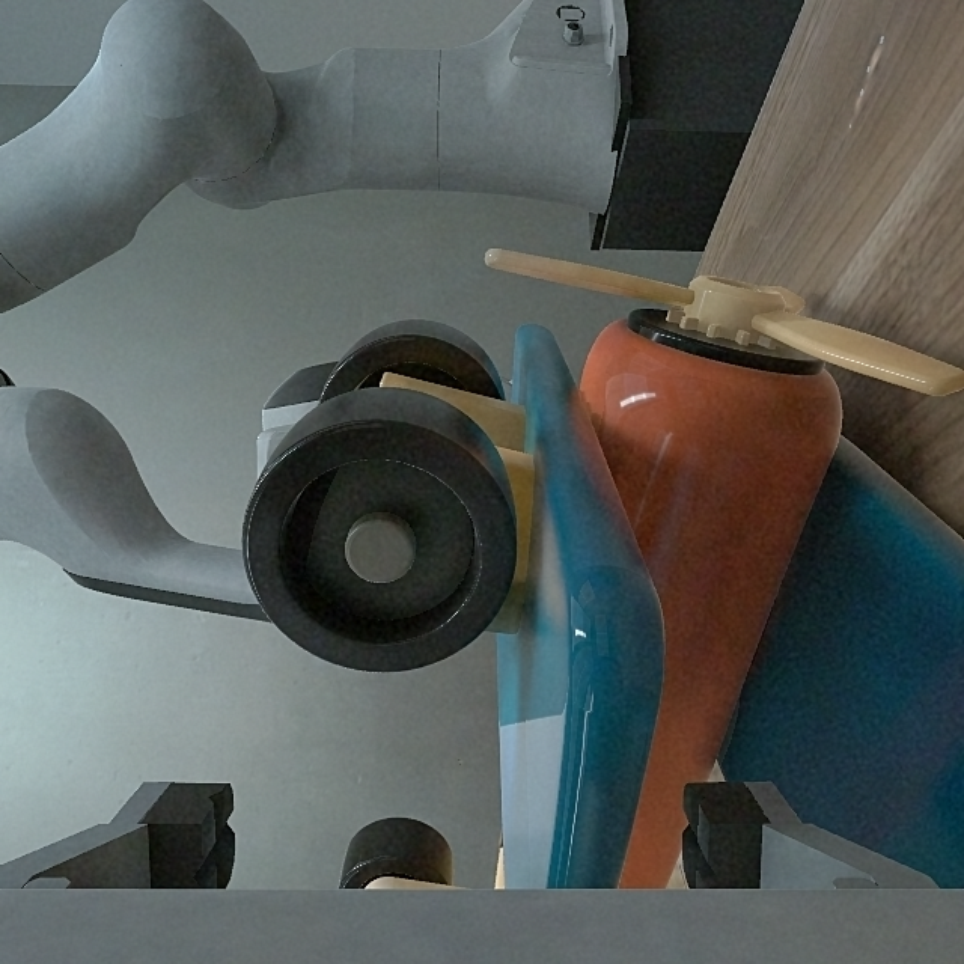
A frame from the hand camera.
What lateral and vertical jog brings the TCP onto the line toward the surface at <835, 634>? right 8.9 centimeters and up 1.5 centimeters
Work out how far left or right the surface at <939, 196> is from the claw. right 11.1 centimeters
what is distance of the surface at <939, 196> to the camera around 20.8 centimeters
Along the gripper's pointing direction, would the surface at <460, 341> lie beyond a 29 centimeters advance? Reply YES or NO. NO
